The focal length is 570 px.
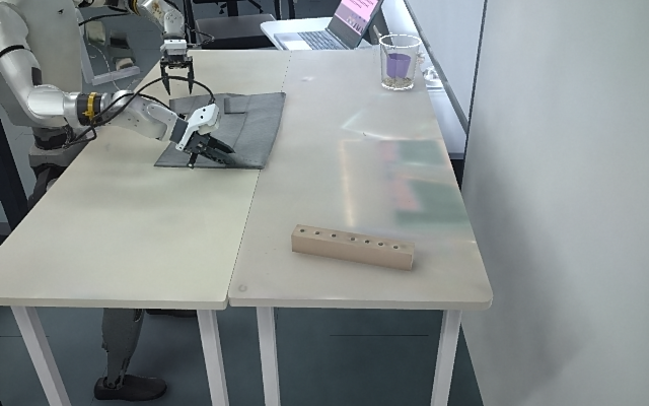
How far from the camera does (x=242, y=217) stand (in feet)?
3.34

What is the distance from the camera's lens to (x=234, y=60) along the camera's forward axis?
1746 mm

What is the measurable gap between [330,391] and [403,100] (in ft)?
2.77

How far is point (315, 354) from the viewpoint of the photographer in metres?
1.77

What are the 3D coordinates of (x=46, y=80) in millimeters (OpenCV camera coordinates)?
(-583, -256, 1202)

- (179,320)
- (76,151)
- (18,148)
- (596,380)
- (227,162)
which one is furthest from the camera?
(18,148)

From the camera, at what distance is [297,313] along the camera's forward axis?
1924mm

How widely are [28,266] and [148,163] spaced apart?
13.87 inches

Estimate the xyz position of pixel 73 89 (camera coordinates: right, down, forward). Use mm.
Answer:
(-571, -257, 1304)

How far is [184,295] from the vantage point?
2.766 ft

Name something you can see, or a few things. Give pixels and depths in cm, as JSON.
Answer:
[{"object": "wooden block", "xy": [360, 252], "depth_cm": 89.3}, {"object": "clear container", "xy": [406, 58], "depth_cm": 146.8}]

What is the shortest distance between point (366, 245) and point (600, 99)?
1.433 feet

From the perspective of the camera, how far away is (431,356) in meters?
1.76

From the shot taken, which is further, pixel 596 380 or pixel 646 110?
pixel 596 380

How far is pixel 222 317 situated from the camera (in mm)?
1911

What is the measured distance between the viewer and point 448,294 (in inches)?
33.11

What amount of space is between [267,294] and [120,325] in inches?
31.69

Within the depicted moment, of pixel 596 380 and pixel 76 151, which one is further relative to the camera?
pixel 76 151
